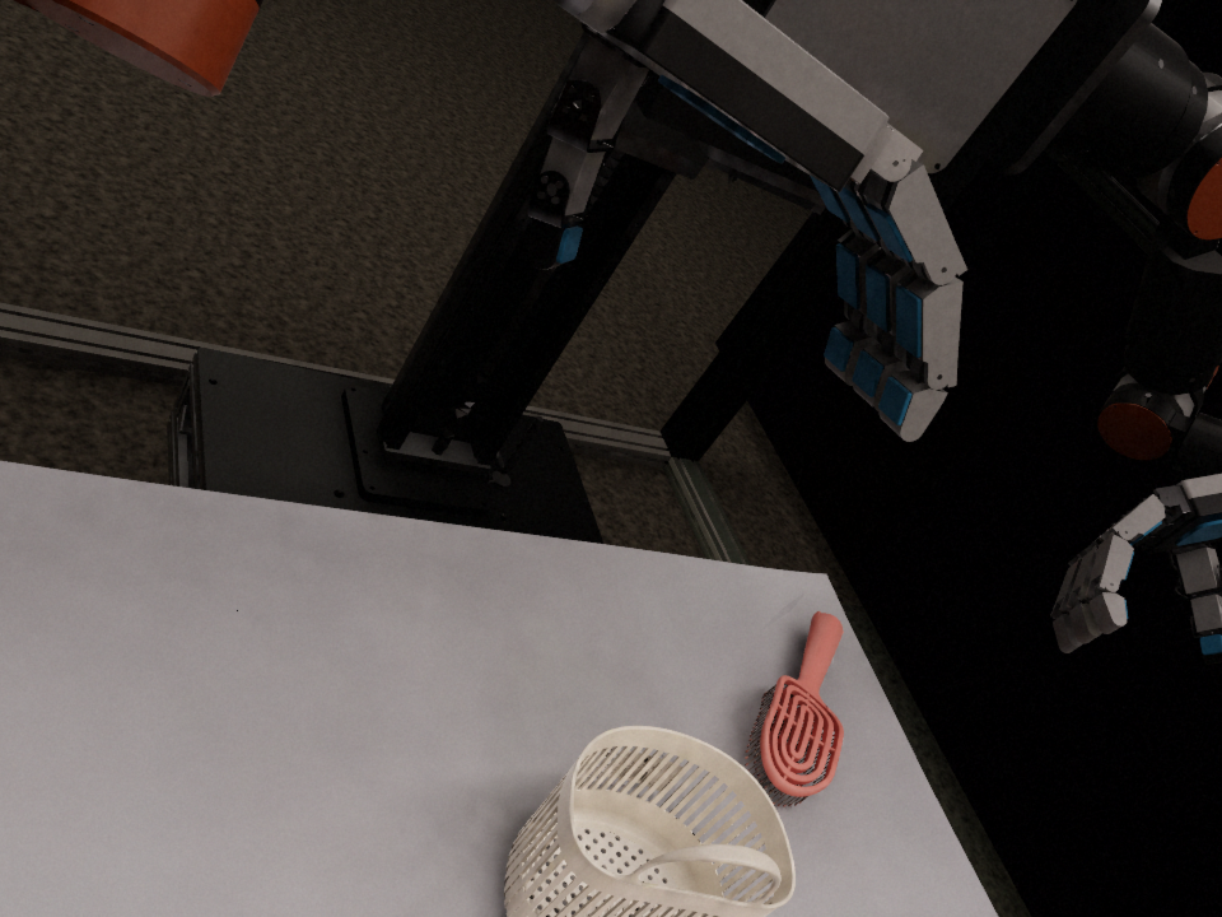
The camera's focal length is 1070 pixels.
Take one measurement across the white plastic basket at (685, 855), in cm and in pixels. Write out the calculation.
True span ~ 16.5 cm
Edge pixels: (528, 821), (781, 821)
Span in pixels = 781 - 528 = 253 px
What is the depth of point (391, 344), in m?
2.163
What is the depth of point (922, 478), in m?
2.242
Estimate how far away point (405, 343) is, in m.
2.192
